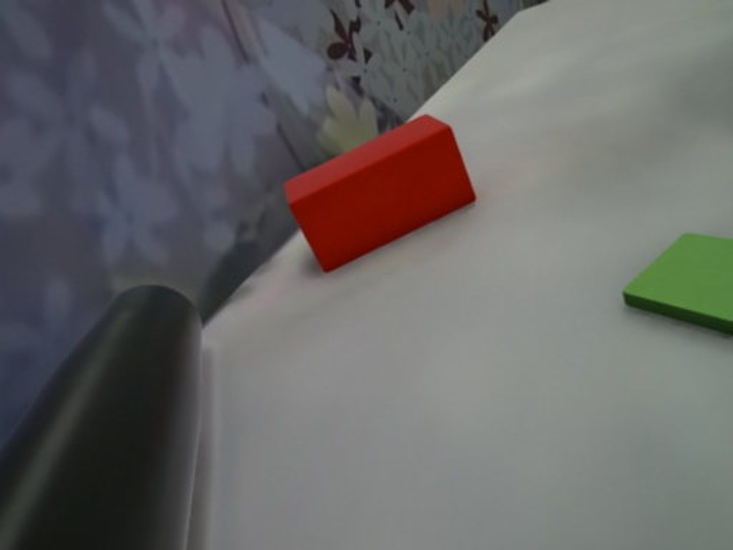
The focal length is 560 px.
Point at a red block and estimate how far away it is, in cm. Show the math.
Position in the image: (425, 155)
Opposite edges: (300, 230), (460, 152)
Apparent size = sqrt((460 - 300)^2 + (230 - 152)^2) = 178 px
True size ≈ 6.1 cm
Distance from the camera = focal length * true size / apparent size = 560 * 6.1 / 178 = 19.2 cm
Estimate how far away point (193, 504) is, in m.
0.128
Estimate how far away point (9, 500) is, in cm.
8.6
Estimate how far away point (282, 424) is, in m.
0.141
